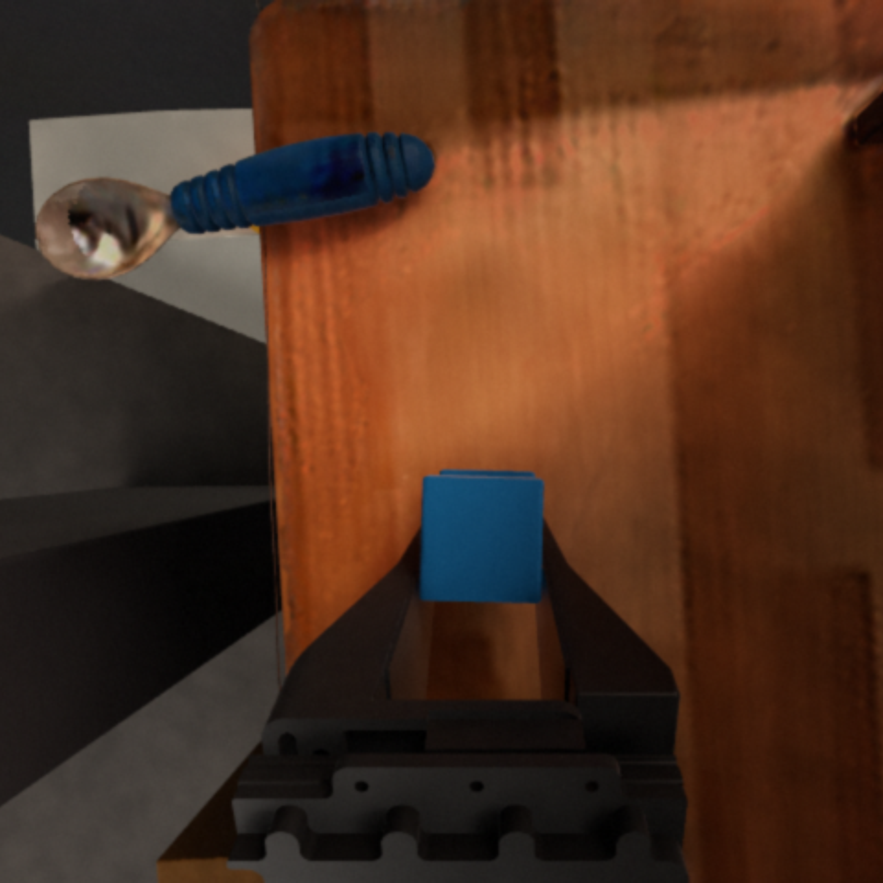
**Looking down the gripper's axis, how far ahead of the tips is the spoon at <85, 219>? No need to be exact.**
about 6 centimeters

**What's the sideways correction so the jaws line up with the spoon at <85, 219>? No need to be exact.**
left: 14 centimeters

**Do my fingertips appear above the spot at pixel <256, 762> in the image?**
yes

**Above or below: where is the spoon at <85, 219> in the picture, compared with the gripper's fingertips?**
above

